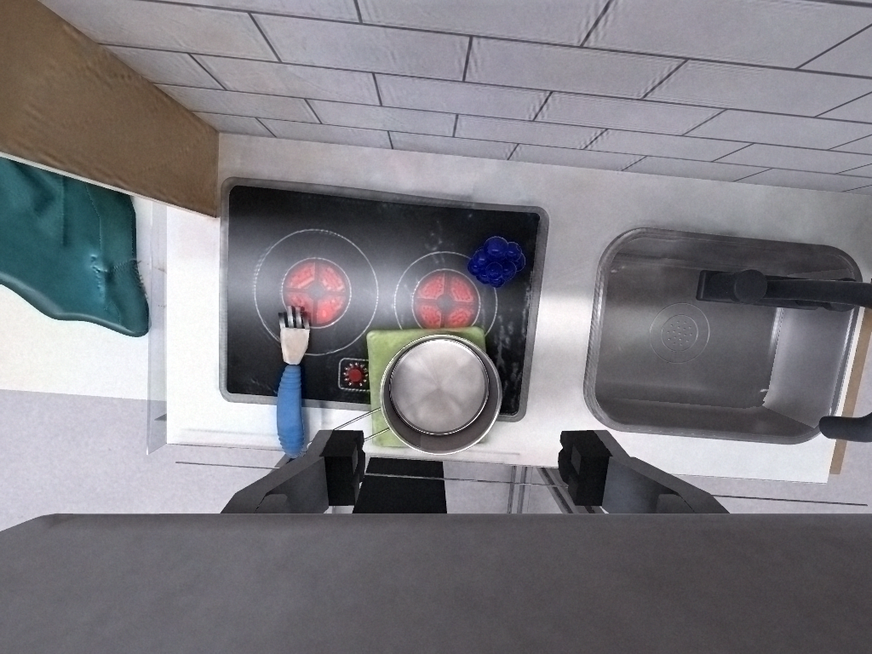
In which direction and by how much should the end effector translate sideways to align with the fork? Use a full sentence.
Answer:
The arm's lateral step to align the jaws with the fork is 5.3 inches left.
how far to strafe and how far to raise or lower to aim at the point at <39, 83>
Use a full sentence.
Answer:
The sideways and vertical offset from the gripper's axis to the point at <39, 83> is 7.6 inches left and 5.4 inches up.
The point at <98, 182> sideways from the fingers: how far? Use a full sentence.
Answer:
Taken left-right from the claw, the point at <98, 182> is located 7.9 inches left.
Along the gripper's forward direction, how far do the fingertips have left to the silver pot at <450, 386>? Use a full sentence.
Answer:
Ignoring sideways offset, the silver pot is ahead of the fingertips along the approach axis by 7.3 inches.
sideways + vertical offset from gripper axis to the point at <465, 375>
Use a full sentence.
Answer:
The in-plane displacement from the gripper axis to the point at <465, 375> amounts to 0.7 inches right and 2.2 inches down.
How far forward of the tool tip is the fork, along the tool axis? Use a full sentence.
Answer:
Only counting the approach direction, the fork is forward of the fingertip plane by 7.0 inches.
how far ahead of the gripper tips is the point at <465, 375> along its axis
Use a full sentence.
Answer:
The remaining forward travel before the fingers are even with the point at <465, 375> is 7.4 inches.
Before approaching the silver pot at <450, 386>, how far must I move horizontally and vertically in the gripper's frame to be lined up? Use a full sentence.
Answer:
To line the gripper up with the silver pot at <450, 386> in its own frame, it should move 0.1 inches right and 2.6 inches down.
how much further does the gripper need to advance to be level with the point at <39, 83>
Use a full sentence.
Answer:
Along the tool axis, the point at <39, 83> sits beyond the tool tip by 3.2 inches.
